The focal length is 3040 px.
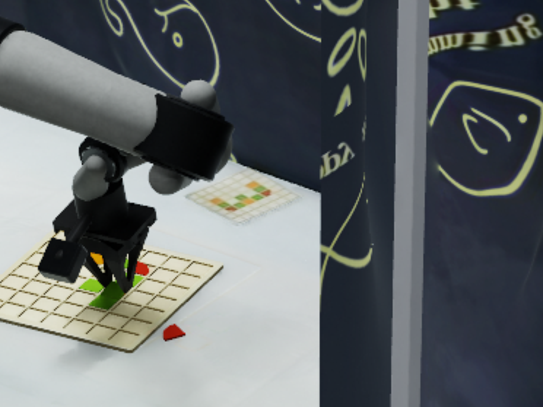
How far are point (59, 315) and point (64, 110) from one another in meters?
0.514

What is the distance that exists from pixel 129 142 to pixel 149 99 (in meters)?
0.046

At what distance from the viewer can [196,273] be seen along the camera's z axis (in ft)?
11.547

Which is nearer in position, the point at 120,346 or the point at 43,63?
the point at 43,63

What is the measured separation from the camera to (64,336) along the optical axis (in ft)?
11.140

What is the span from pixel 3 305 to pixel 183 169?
571 millimetres

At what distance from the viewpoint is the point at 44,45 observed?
2.987 meters

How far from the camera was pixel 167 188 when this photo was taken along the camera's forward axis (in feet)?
9.766

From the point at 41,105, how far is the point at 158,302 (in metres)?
0.536

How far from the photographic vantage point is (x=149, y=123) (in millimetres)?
2956

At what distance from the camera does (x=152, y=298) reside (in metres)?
3.464

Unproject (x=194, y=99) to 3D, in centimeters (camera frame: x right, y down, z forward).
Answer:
(-7.5, -10.1, 297.3)

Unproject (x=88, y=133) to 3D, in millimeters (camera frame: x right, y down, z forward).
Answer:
(-180, -69, 2981)

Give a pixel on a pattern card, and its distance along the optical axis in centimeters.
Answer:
[244, 200], 367.9 centimeters

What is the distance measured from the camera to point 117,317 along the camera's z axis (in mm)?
3431

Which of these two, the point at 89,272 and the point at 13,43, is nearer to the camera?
the point at 13,43

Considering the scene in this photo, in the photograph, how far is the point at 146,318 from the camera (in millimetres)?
3428

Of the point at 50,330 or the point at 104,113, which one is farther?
the point at 50,330
